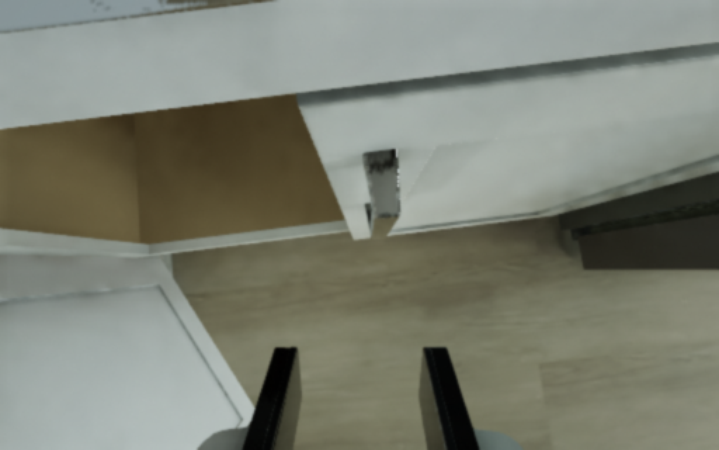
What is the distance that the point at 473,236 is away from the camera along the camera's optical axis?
2.570 ft

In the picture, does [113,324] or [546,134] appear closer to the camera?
[546,134]

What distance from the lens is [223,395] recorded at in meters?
0.59

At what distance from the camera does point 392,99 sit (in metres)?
0.11

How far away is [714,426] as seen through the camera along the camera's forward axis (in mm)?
730

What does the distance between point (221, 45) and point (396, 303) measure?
73.2cm

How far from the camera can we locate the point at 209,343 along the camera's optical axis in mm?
646

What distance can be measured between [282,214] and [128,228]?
0.890 ft

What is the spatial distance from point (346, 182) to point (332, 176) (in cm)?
1.8

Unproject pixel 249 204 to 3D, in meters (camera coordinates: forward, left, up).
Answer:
(0.658, 0.207, 0.038)

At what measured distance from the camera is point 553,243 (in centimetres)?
77.9

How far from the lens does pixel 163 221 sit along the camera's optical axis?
2.149 ft

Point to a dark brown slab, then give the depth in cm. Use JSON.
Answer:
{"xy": [671, 239], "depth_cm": 48.4}

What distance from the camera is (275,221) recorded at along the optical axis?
0.65 m

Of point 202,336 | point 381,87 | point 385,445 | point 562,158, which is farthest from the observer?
point 385,445

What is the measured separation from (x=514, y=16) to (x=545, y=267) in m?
0.80

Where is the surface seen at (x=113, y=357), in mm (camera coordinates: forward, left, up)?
(434, 306, -165)

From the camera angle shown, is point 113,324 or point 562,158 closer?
point 562,158
